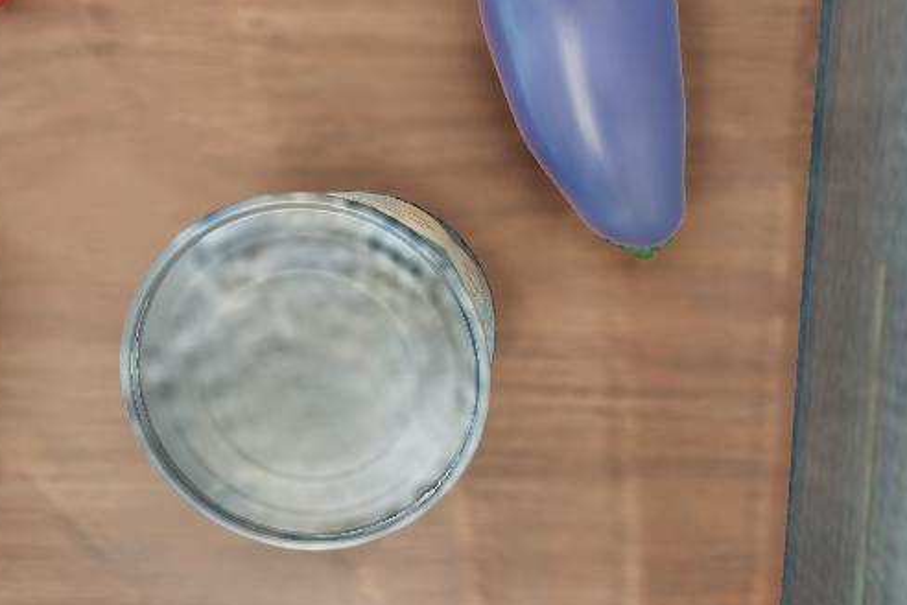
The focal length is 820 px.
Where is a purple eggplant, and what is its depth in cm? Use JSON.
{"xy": [576, 21], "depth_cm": 14.8}
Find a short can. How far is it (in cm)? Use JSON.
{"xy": [369, 338], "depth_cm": 14.7}
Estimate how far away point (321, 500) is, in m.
0.152
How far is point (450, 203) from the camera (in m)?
0.193
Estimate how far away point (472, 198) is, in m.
0.193
